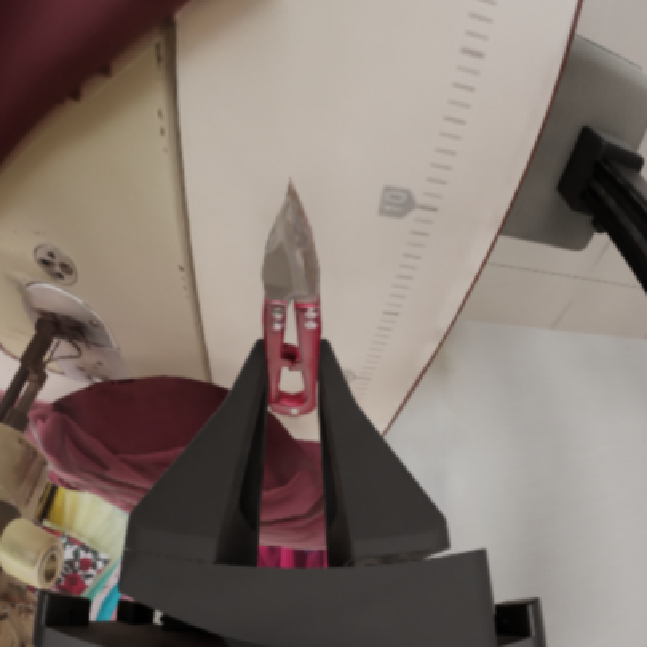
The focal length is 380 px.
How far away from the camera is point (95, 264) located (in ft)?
0.47

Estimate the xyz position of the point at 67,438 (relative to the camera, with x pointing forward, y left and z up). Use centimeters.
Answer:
(25.0, 19.9, -9.9)

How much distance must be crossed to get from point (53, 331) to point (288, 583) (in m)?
0.19

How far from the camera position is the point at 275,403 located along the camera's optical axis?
148 millimetres

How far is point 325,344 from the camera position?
12.4 cm

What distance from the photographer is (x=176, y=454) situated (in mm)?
196

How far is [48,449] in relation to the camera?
283mm

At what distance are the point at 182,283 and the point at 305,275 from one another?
0.230 ft

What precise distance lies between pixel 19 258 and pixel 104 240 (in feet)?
0.20

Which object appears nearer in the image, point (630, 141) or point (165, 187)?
point (165, 187)

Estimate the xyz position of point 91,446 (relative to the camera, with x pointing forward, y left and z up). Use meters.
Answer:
(0.230, 0.162, -0.093)

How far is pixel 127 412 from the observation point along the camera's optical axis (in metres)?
0.20

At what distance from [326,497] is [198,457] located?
0.05 metres

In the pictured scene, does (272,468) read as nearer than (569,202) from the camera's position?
Yes

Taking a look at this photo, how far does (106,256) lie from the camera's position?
13.8 cm

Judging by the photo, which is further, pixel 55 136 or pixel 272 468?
pixel 272 468

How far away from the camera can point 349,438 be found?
87 mm
